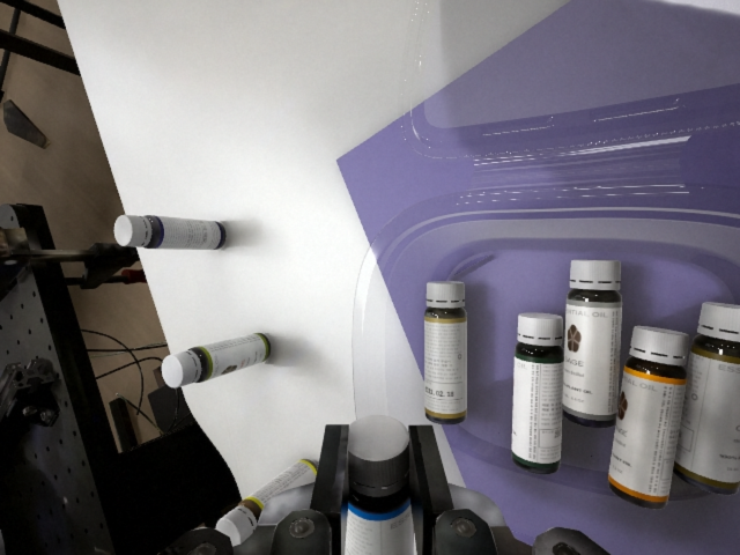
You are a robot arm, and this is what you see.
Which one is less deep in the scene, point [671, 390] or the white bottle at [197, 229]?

Point [671, 390]

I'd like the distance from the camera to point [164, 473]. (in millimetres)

484 mm

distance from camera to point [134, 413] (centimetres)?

165.6 cm

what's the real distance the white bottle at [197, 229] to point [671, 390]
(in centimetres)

30.3 cm

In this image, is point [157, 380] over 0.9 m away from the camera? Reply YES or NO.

YES

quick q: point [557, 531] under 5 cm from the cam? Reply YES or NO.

NO

